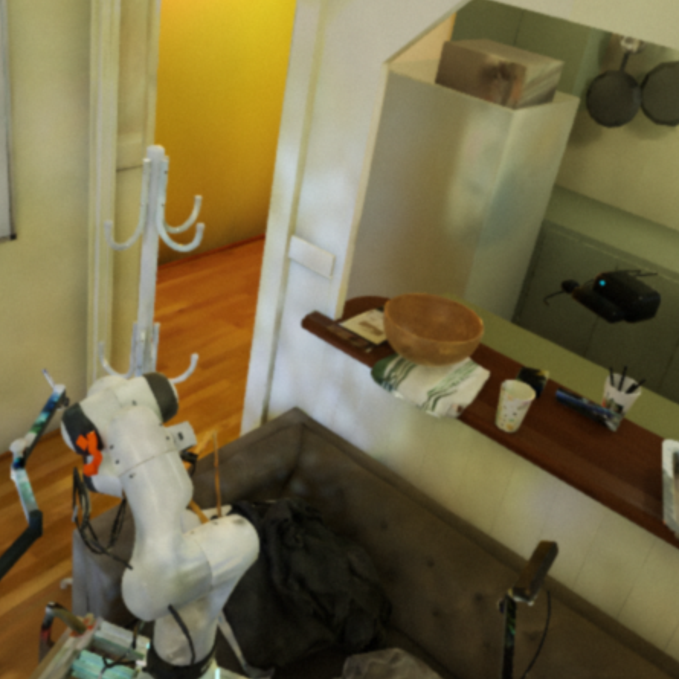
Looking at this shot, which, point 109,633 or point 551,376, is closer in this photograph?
point 109,633

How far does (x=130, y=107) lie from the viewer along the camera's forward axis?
2784 millimetres

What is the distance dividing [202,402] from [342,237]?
166.1cm

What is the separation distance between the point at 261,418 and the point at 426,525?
2.363ft

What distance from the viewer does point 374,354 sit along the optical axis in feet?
7.051

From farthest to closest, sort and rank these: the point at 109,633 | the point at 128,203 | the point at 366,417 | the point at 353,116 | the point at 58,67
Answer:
the point at 128,203 → the point at 58,67 → the point at 366,417 → the point at 353,116 → the point at 109,633

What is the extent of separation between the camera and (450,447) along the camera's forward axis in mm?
2145

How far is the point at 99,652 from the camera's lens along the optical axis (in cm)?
162.2

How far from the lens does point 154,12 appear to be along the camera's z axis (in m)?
2.660

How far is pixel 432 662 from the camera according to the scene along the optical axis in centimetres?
206.2

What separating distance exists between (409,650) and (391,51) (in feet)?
5.127

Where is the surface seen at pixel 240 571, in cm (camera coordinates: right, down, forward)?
(-17.4, 40.8, 137.8)

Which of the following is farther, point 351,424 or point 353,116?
point 351,424

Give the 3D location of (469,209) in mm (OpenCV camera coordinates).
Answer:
(569, -569, 3288)

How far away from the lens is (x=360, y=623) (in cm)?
197.3

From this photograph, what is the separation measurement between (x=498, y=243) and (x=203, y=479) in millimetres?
1940

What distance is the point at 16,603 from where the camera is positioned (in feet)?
8.312
